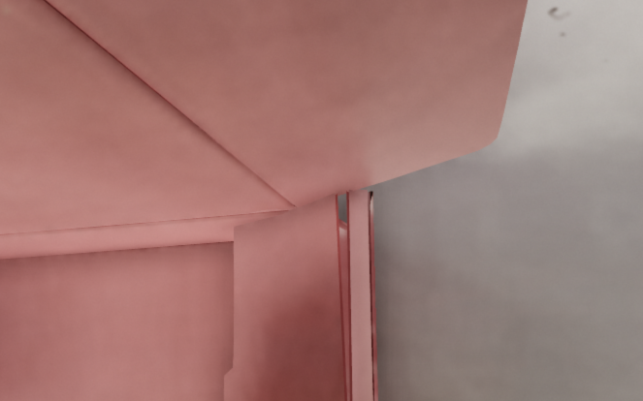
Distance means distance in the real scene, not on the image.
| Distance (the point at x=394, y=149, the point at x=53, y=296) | 5.3 inches |
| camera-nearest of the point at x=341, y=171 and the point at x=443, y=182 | the point at x=341, y=171 |
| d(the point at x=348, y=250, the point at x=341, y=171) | 0.6 inches |
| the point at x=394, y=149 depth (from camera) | 2.7 inches |
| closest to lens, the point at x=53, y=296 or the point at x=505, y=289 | the point at x=505, y=289 |
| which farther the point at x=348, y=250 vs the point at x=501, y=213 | the point at x=501, y=213 |
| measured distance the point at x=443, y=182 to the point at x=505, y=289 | 1.3 inches |
